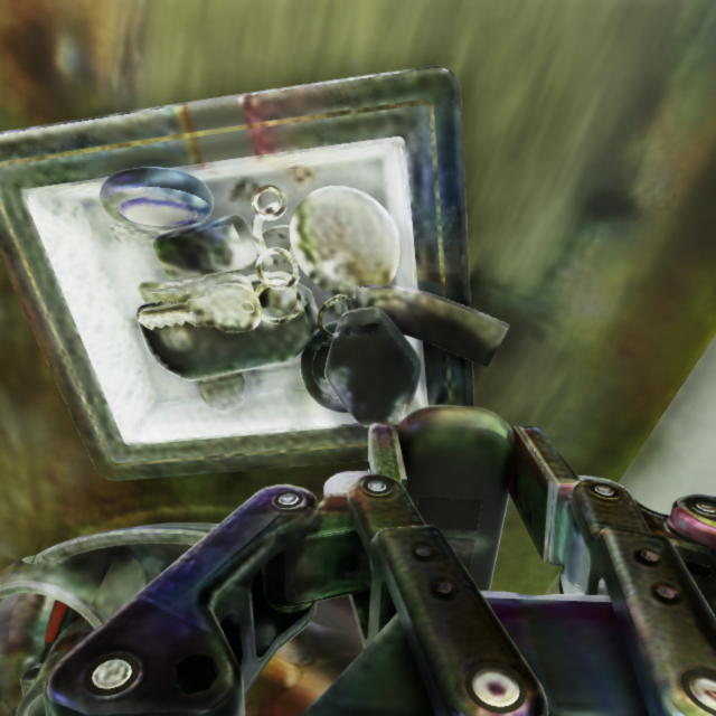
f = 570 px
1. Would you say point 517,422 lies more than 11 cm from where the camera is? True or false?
true
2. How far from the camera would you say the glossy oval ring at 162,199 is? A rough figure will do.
19 cm
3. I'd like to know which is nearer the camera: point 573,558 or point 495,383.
point 573,558
